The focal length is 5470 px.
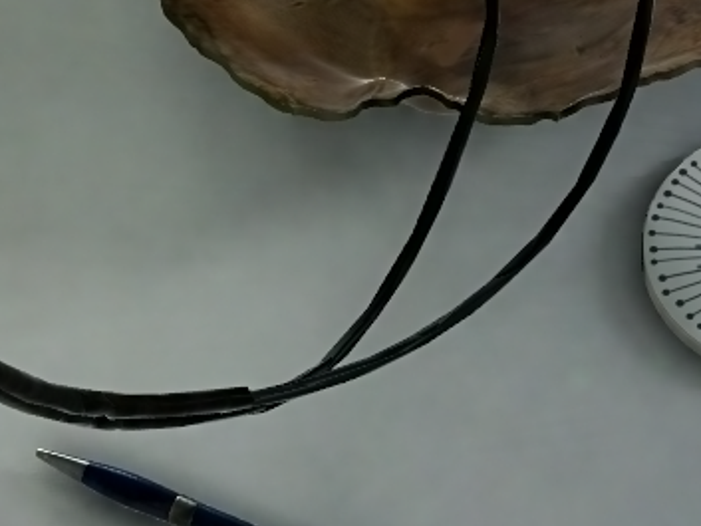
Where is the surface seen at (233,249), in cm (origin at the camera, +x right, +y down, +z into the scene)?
(-4.0, -0.5, 186.9)

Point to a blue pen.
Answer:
[151, 493]

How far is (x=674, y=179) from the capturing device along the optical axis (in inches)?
73.68

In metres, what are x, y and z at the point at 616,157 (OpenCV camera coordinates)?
(0.092, -0.036, 1.887)

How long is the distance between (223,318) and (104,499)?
0.082m

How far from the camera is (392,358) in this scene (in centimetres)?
172.1

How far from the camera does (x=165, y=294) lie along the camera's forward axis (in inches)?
73.19

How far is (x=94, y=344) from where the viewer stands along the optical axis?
1.848 meters

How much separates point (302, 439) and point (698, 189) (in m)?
0.165

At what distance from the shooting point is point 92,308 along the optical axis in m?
1.857

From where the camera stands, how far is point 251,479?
1.815m

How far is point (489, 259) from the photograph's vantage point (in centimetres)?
186.4

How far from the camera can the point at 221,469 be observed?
1818mm

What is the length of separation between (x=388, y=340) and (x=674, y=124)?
0.437 ft

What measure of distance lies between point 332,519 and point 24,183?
175mm
